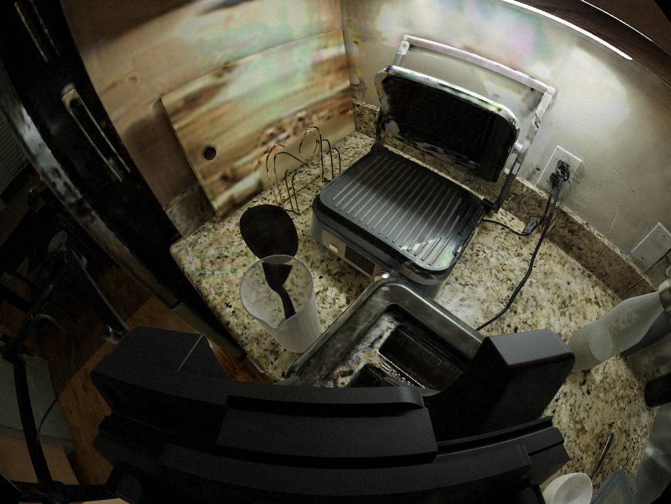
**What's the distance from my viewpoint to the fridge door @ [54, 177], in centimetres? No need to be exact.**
31 centimetres.

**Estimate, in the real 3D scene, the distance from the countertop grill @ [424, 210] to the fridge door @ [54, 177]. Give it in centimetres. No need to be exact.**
70 centimetres.

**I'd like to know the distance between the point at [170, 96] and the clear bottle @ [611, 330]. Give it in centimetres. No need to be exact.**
84 centimetres.

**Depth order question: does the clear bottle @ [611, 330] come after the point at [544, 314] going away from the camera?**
No.

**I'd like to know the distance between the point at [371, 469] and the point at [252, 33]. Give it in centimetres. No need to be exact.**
65 centimetres.

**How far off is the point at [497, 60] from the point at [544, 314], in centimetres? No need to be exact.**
52 centimetres.

